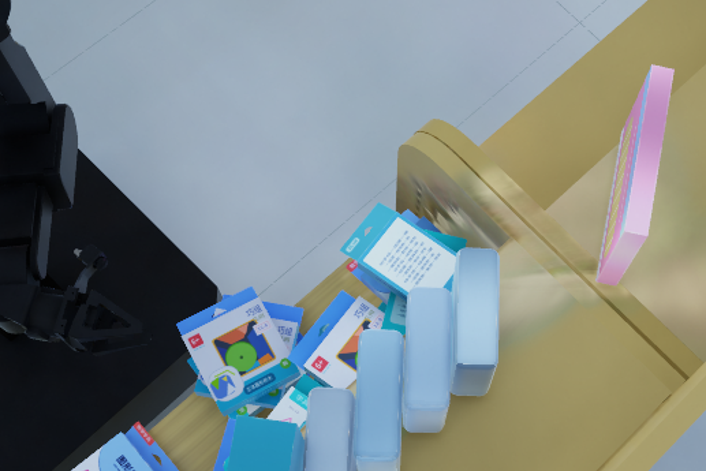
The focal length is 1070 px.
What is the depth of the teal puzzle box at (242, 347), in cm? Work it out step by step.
True span ≈ 11.4 cm
Opposite edges: (199, 370), (277, 329)
Span in pixels = √((277 − 199)² + (370 − 329)²) = 88 px
Depth = focal length × true span / span in pixels = 1070 × 11.4 / 88 = 138.6 cm
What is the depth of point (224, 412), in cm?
141.2
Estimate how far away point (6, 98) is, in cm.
142.0
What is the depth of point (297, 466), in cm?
102.4
